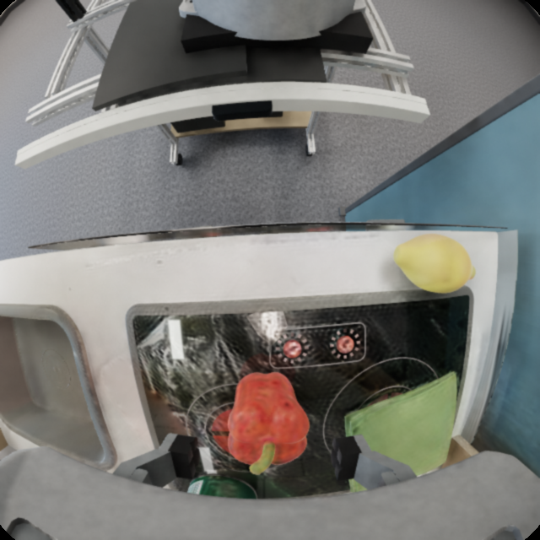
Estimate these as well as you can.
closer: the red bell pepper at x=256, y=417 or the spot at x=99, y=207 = red bell pepper at x=256, y=417
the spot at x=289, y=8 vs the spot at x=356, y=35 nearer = spot at x=289, y=8
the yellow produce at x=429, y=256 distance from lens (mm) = 134
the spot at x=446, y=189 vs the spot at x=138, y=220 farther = spot at x=138, y=220
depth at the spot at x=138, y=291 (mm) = 168
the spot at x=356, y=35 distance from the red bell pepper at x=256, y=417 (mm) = 298
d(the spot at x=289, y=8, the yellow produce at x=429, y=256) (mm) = 209
